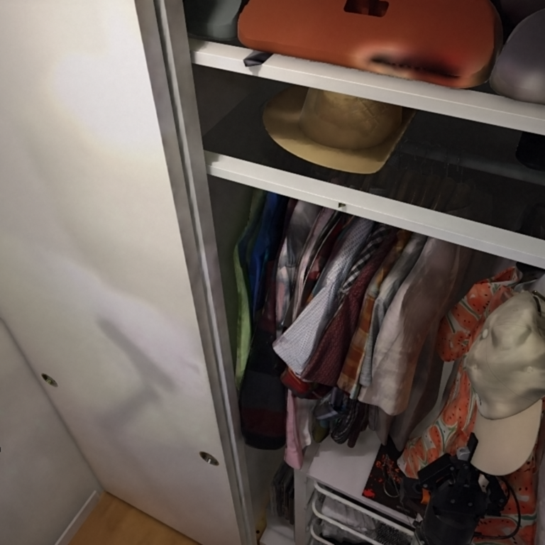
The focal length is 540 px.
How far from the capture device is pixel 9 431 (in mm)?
1743

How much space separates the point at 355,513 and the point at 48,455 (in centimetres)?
110.7

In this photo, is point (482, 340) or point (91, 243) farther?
point (91, 243)

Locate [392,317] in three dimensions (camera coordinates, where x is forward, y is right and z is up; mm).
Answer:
(1042, 229, -86)

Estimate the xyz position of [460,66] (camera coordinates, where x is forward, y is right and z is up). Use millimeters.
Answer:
(642, 223, 243)

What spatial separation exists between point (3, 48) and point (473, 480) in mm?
927

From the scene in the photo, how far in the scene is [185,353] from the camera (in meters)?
1.176

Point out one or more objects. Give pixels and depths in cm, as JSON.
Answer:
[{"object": "pink shirt", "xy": [298, 443], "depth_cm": 144.0}, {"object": "dark red shirt", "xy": [345, 316], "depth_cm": 106.4}, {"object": "dark sweater", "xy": [262, 404], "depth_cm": 137.4}, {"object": "beige cap", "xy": [515, 394], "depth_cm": 69.4}]

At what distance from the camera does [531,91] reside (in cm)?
61.4

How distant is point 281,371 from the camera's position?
1.282m

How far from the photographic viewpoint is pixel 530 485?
86.9cm

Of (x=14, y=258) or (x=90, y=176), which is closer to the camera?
(x=90, y=176)

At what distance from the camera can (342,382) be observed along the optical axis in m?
1.151

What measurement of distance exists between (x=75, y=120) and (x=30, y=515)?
170.6cm

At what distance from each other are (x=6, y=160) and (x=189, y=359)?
534 millimetres

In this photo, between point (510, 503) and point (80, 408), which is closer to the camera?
point (510, 503)

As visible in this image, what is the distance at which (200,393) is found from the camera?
4.182 feet

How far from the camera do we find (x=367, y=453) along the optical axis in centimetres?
157.7
